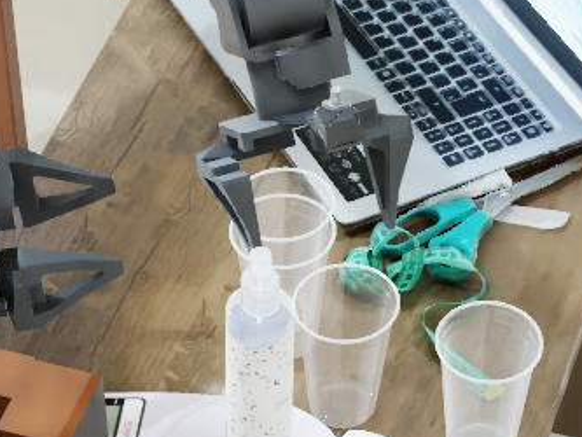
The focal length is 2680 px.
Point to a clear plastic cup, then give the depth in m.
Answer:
[343,312], 1.994 m

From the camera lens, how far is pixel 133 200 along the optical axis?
7.175 feet

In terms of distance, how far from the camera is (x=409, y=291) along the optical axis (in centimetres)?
210.8

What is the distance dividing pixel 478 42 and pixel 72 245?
40.6cm

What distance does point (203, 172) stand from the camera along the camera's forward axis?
1911 millimetres

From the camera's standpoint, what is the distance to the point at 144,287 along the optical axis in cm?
211.4

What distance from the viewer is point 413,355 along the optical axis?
6.749 feet

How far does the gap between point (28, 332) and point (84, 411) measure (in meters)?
1.281

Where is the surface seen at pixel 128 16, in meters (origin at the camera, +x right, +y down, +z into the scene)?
(-0.143, -0.177, 2.357)

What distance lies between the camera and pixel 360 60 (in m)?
2.287

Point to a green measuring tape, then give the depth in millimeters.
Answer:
[374, 259], 2103 millimeters

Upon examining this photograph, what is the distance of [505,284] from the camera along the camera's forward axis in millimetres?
2112

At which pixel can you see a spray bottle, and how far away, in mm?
(259, 373), 1827 mm

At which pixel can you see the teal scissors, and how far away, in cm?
[472, 228], 214.3 cm

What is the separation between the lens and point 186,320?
208.7 cm

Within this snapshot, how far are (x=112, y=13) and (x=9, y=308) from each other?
1631mm

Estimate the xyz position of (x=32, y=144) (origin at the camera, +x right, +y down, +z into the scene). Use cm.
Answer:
(-32.4, -9.3, 335.8)
